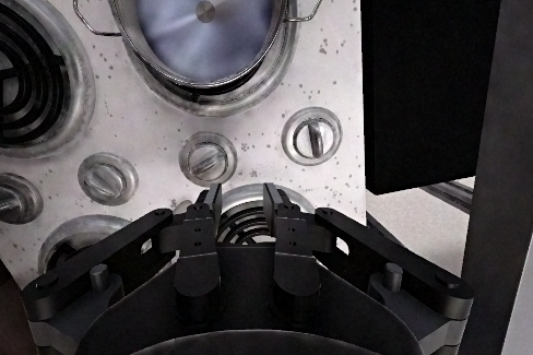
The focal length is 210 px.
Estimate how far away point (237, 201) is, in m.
0.20
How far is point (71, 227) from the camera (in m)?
0.20
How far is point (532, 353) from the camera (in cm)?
18.2
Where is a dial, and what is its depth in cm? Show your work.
Position in the image: (315, 138)
Edges: (298, 153), (328, 123)
Apparent span = √((328 - 298)² + (153 - 123)²) = 42 px
Actual span ≈ 3.5 cm
Depth = focal length · actual span / apparent span = 210 · 3.5 / 42 = 17.5 cm
